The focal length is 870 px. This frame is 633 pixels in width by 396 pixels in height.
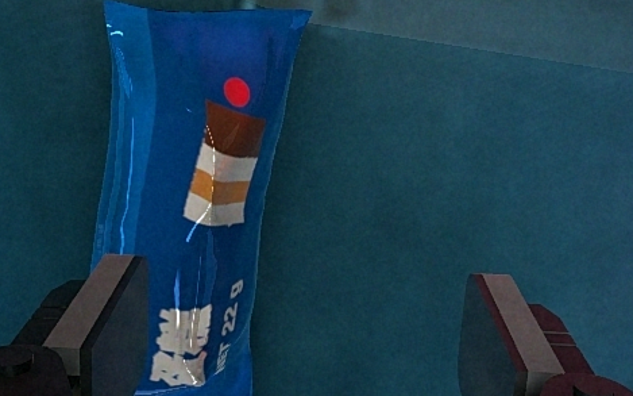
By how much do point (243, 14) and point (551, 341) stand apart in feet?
0.374

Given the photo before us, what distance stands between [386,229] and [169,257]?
0.235 feet

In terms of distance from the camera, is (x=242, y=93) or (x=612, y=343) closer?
(x=242, y=93)

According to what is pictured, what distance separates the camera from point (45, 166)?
24.1 centimetres

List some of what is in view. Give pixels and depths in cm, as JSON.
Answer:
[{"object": "blue packet", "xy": [213, 179], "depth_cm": 19.0}]

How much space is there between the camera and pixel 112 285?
0.136 metres

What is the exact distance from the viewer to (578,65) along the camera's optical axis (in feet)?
0.757

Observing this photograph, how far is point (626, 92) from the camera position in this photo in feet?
0.763

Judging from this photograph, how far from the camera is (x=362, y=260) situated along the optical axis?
0.248 m

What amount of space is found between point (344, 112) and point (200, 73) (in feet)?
0.176

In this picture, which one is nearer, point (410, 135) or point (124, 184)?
point (124, 184)

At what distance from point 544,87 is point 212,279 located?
0.337ft

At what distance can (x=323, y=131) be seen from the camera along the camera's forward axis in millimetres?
237

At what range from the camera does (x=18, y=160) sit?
241 millimetres

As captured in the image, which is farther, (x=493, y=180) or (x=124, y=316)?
(x=493, y=180)

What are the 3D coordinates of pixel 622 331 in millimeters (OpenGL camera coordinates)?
(89, -39, -254)

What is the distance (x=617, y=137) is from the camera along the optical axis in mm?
236

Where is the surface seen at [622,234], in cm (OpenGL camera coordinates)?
(8.7, -1.0, -24.5)
